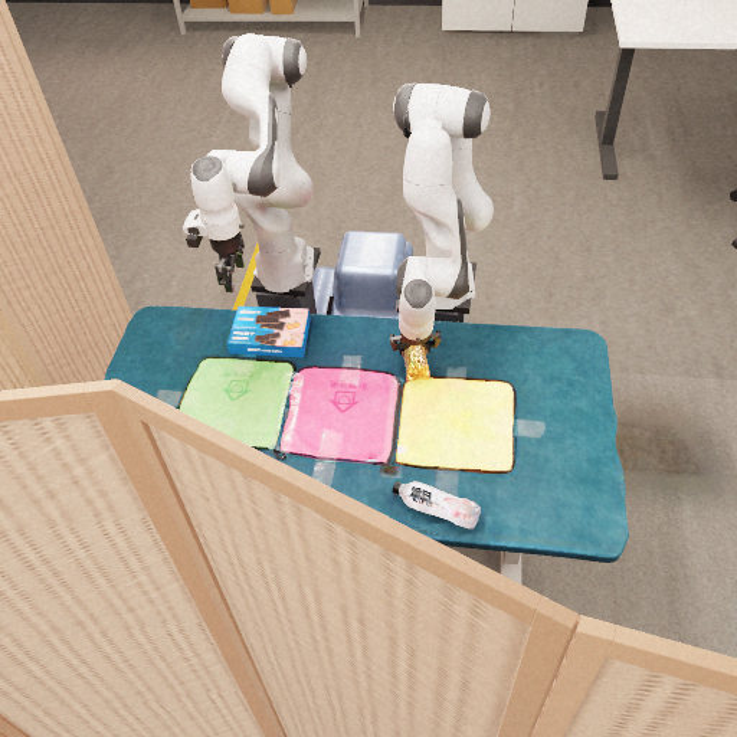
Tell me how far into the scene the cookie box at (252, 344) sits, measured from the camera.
2.1 m
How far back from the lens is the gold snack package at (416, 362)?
2.0 m
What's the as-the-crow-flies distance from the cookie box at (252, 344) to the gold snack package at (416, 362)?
0.5 m
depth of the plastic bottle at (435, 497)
1.7 m
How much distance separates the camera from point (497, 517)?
1.8 m
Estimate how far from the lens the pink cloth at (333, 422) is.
2.0 m
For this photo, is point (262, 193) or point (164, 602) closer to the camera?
point (164, 602)
